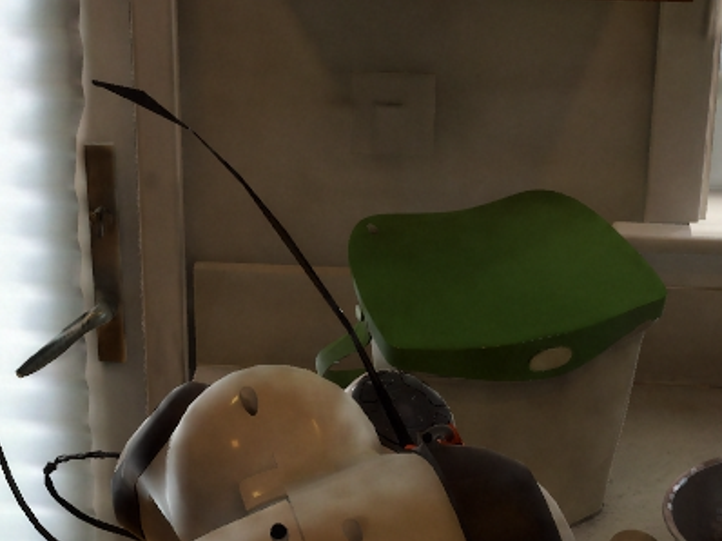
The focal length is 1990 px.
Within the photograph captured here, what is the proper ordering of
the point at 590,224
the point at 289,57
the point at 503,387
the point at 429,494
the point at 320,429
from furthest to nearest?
the point at 289,57 → the point at 590,224 → the point at 503,387 → the point at 320,429 → the point at 429,494

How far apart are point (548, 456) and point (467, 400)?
10.6cm

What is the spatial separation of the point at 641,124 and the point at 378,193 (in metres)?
0.258

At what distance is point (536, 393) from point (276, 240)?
41.0 centimetres

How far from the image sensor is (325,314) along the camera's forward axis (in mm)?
1950

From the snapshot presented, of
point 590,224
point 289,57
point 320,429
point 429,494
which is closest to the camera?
point 429,494

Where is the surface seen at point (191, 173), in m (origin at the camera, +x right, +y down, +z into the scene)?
(-0.163, -0.093, 1.915)

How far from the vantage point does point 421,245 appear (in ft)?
5.566

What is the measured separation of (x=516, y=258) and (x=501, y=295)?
0.063 m

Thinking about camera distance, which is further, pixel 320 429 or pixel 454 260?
pixel 454 260

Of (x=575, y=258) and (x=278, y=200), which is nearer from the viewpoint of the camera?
(x=575, y=258)

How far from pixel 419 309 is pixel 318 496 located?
2.518ft

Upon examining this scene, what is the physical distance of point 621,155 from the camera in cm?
187.4

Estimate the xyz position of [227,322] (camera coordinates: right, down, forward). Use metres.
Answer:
(-0.131, 0.051, 1.961)

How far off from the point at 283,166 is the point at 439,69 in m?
0.179

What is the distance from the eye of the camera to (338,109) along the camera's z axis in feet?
6.153

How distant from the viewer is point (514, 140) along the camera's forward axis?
1876 millimetres

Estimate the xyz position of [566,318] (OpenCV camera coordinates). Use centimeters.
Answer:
(16.6, 3.9, 160.8)

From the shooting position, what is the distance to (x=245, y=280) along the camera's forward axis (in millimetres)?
1940

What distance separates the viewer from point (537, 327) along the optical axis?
1.593m

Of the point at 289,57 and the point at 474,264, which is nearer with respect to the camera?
the point at 474,264

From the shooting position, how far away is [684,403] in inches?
75.74

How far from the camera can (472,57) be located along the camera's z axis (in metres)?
1.843
